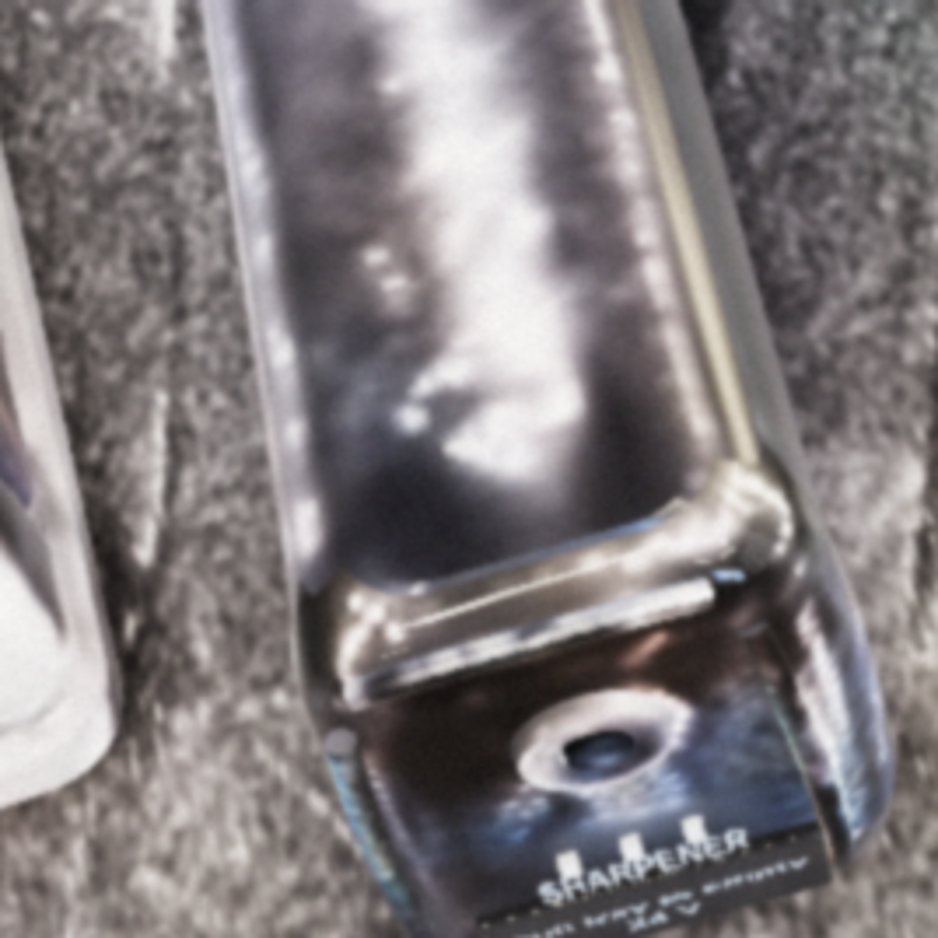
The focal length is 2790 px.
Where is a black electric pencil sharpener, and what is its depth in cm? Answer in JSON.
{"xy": [463, 183], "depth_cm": 37.5}
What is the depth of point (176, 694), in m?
0.46
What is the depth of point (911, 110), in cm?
48.9
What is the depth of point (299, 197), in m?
0.38
